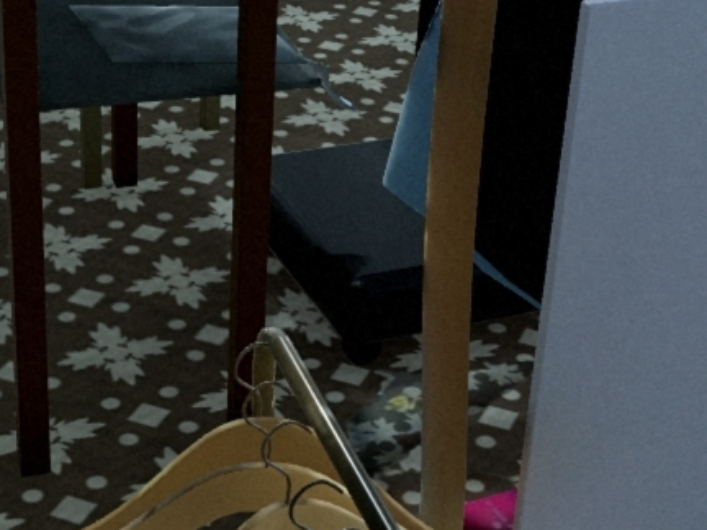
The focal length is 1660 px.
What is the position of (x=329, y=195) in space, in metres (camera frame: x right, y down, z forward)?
(-0.047, -0.136, 3.239)

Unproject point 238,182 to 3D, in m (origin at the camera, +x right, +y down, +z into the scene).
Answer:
(-0.186, -0.133, 2.661)

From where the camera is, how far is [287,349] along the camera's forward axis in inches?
57.75

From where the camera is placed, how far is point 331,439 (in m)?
1.355

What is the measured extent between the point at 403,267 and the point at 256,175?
46.3 centimetres

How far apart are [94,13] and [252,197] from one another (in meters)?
0.443

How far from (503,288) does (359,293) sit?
291 millimetres

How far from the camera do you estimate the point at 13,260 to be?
2.574 m

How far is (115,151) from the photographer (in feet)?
12.016

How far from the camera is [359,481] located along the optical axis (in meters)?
1.306

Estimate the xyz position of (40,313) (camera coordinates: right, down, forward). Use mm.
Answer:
(-503, 78, 2635)

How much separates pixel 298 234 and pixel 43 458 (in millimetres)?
670

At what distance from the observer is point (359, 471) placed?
131.6cm

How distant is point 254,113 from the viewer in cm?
258.7

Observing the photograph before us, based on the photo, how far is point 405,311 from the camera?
3.005 m

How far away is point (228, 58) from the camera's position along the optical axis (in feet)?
8.710
